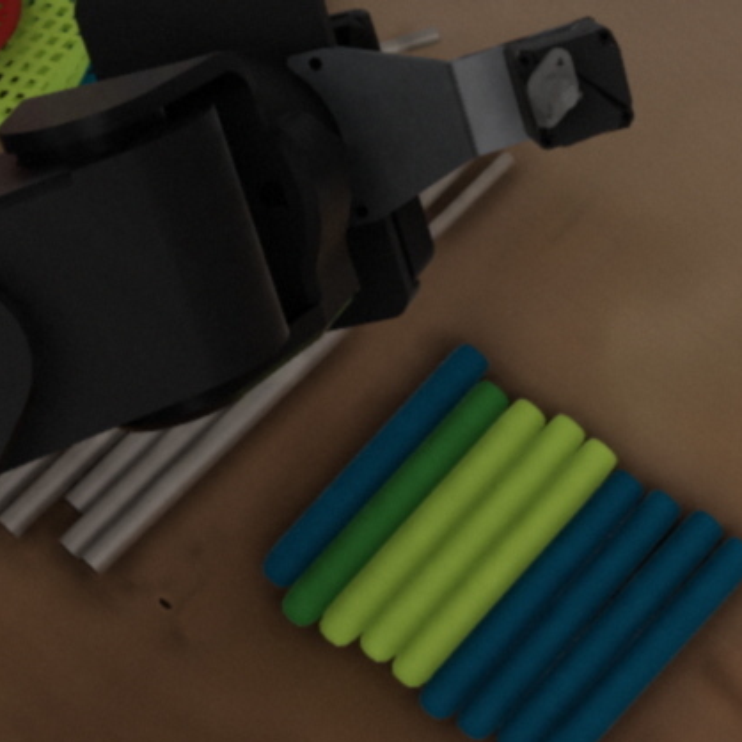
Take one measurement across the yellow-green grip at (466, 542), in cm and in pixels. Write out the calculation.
Actual size ≈ 10.3 cm
Opposite edges: (368, 654), (574, 421)
Size in pixels = sqrt((574 - 368)^2 + (654 - 421)^2) = 311 px
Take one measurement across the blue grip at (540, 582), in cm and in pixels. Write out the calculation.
Actual size ≈ 10.2 cm
Opposite edges: (428, 711), (633, 477)
Size in pixels = sqrt((633 - 428)^2 + (711 - 477)^2) = 311 px
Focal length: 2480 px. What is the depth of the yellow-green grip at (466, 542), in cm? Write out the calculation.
Depth = focal length * actual size / size in pixels = 2480 * 10.3 / 311 = 82.1 cm
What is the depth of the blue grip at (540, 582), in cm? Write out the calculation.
Depth = focal length * actual size / size in pixels = 2480 * 10.2 / 311 = 81.3 cm
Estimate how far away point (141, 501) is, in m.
0.809
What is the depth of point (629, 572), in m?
0.809
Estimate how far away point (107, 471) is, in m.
0.810
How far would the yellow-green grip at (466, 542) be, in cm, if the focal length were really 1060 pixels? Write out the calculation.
Depth = focal length * actual size / size in pixels = 1060 * 10.3 / 311 = 35.1 cm
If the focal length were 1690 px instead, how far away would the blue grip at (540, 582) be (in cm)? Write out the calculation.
Depth = focal length * actual size / size in pixels = 1690 * 10.2 / 311 = 55.4 cm
